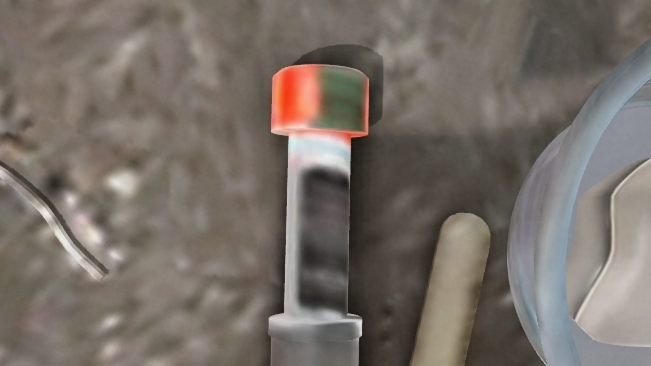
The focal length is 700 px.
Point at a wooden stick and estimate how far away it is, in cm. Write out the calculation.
Location: (456, 304)
Endpoints: (419, 321), (470, 333)
Apparent size = √((470 - 419)² + (333 - 321)²) = 52 px
True size ≈ 1.2 cm
Distance = focal length · true size / apparent size = 700 · 1.2 / 52 = 16.2 cm
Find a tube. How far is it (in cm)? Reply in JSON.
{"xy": [324, 123], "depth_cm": 13.5}
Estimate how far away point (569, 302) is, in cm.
13.7
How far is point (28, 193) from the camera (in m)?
0.14
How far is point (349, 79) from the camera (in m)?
0.14
